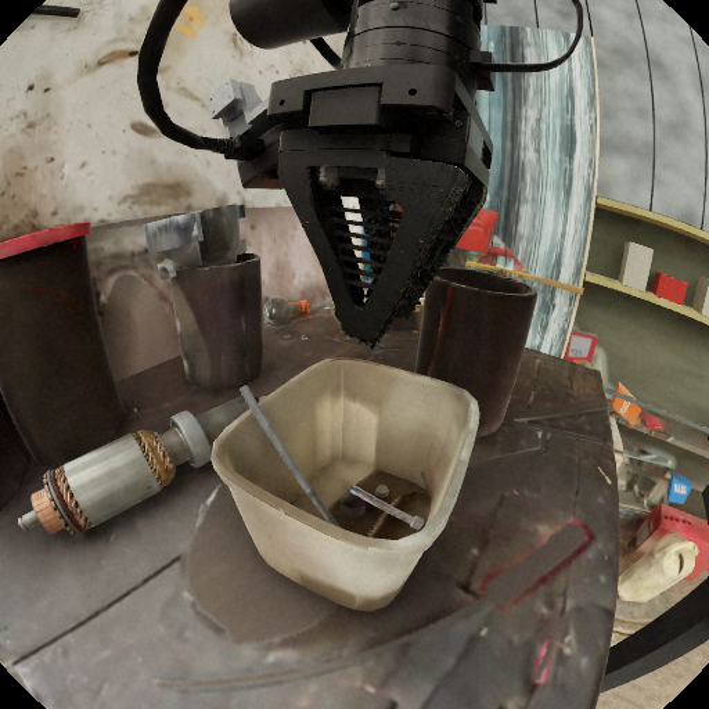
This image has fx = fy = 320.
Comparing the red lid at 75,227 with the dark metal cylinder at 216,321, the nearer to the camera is the red lid.
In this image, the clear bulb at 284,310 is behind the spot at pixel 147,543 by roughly 31 cm.
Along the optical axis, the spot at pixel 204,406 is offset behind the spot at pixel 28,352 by 14 cm.
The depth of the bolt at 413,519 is 17 cm.
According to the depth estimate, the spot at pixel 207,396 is 30 cm from the camera.
